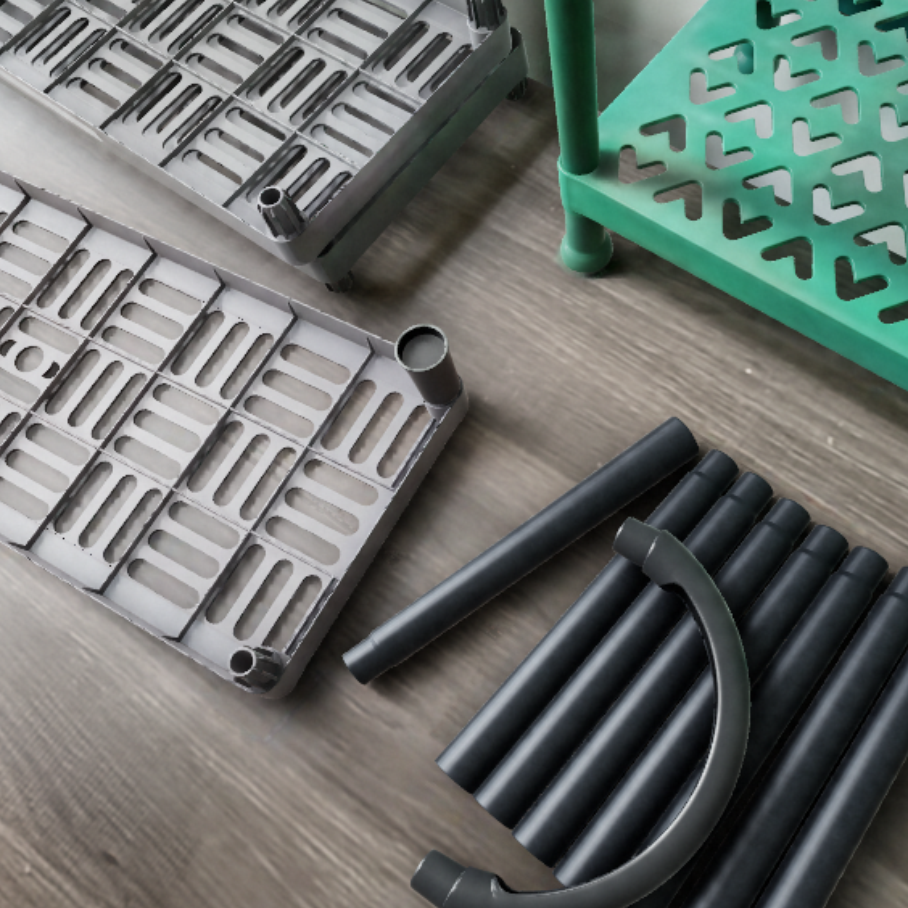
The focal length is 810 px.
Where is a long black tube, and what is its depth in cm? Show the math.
Pixel: (676, 446)
Edges: (351, 673), (690, 431)
Size in the image = √((690 − 351)² + (673 − 431)²) = 417 px
True size ≈ 21.0 cm
Depth = focal length × true size / size in the image = 810 × 21.0 / 417 = 40.8 cm
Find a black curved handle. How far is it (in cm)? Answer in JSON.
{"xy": [443, 883], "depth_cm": 34.1}
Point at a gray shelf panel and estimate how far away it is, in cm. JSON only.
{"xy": [480, 18], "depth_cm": 47.2}
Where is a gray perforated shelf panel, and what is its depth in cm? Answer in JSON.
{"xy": [31, 538], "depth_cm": 46.1}
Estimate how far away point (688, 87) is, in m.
0.434
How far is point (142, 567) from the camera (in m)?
0.455
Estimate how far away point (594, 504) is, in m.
0.412
